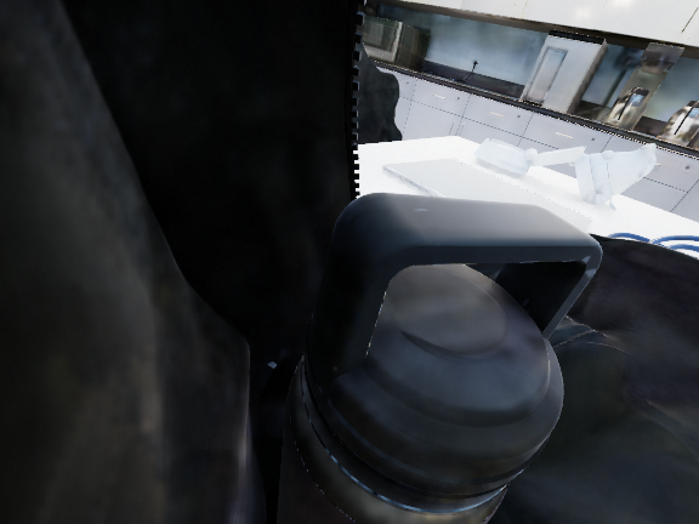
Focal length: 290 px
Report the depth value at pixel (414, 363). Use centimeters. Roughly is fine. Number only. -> 6
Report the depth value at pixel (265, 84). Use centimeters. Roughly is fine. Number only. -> 10
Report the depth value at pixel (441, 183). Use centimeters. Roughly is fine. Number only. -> 42
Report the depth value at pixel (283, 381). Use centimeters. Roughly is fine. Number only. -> 23
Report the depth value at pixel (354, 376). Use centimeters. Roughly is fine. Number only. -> 7
